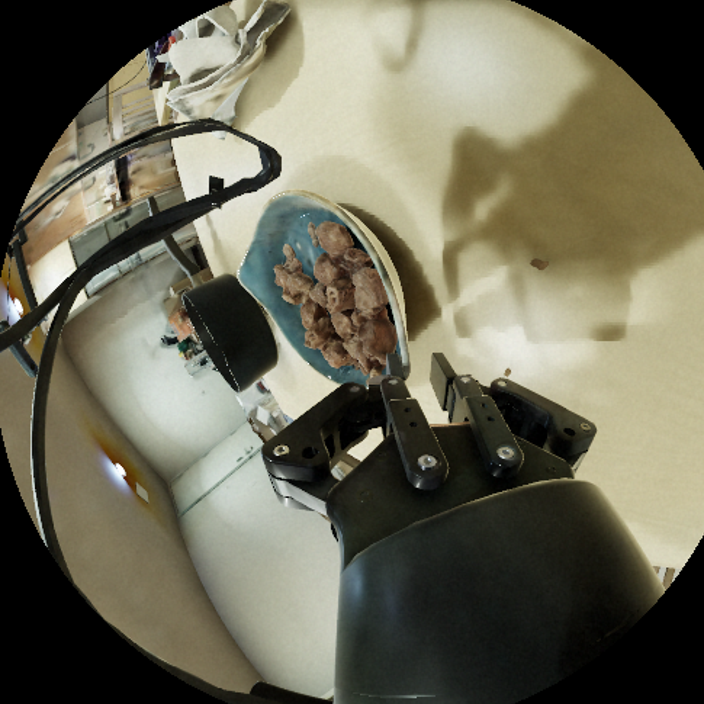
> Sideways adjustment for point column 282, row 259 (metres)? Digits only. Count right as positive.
-0.119
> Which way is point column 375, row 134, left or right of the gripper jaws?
left
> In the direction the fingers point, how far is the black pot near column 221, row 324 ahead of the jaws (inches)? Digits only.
6.6
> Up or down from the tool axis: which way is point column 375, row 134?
up
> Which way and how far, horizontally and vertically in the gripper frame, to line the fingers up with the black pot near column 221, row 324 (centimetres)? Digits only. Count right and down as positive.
-23.9, 1.3
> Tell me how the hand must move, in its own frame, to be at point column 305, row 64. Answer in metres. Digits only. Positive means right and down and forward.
-0.078, -0.236, 0.028
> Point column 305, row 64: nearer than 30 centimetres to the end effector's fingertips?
yes
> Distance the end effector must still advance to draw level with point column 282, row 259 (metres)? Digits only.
0.113
